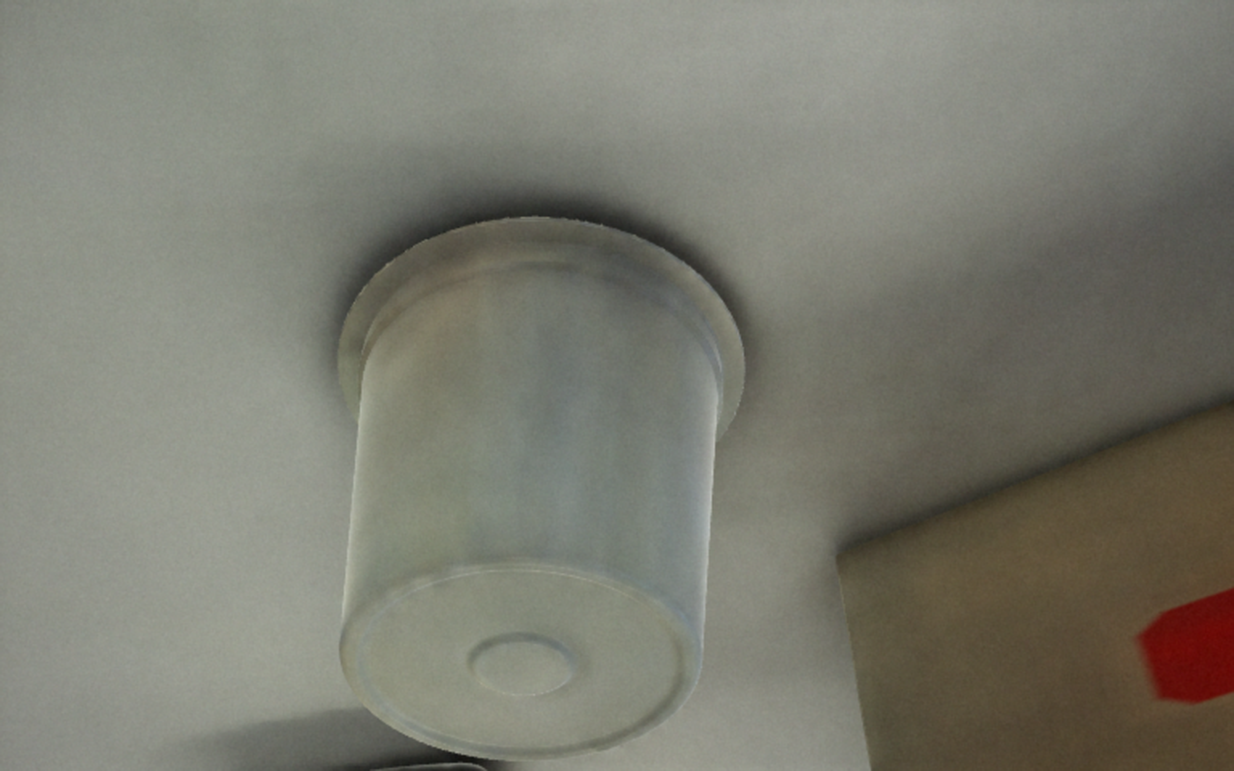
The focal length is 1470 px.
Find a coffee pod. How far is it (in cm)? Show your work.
Location: (580, 378)
Endpoints: (541, 217), (541, 760)
Size in the image = 760 - 217 = 543 px
Actual size: about 6.0 cm
Distance = focal length * actual size / size in the image = 1470 * 6.0 / 543 = 16.2 cm
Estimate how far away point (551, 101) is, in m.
0.156
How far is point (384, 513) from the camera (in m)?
0.146
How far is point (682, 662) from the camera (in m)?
0.149
